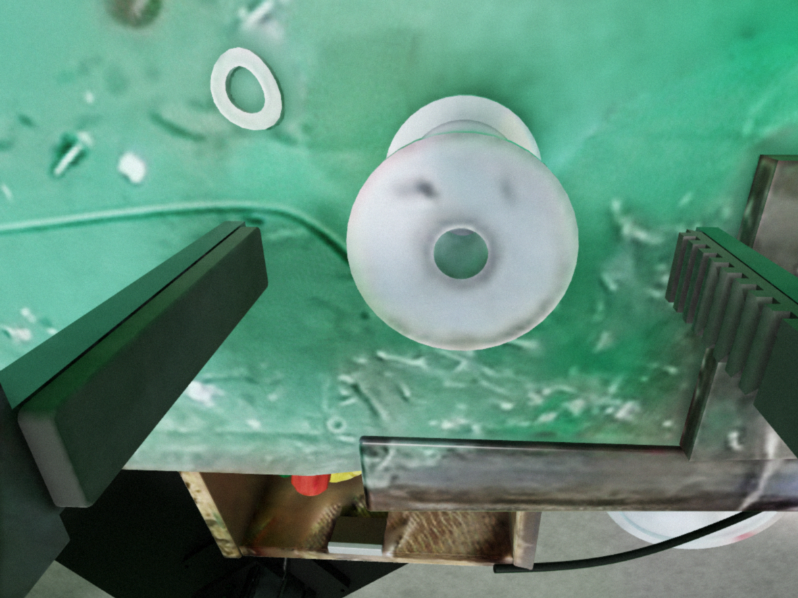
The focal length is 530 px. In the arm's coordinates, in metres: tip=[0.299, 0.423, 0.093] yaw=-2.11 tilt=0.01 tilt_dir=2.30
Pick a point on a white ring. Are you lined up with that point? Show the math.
White ring: at (248, 57)
Spot straight below the gripper: (464, 216)
Offset right in the picture ~ -0.053 m
Offset up in the picture ~ 0.031 m
Picture right, in the arm's axes = (cos(yaw), sin(yaw)) = (cos(-2.11), sin(-2.11)) = (-0.513, -0.858)
Picture up, in the arm's axes = (-sin(yaw), cos(yaw)) = (0.858, -0.513)
Move = offset right * picture right + offset up * picture up = -0.053 * (-0.513, -0.858) + 0.031 * (0.858, -0.513) = (0.054, 0.030) m
New position = tip + move = (0.299, 0.423) + (0.054, 0.030) = (0.353, 0.453) m
Distance to move = sqrt(0.054**2 + 0.030**2) = 0.062 m
Lined up (within 0.02 m)? 0.062 >= 0.02, so no
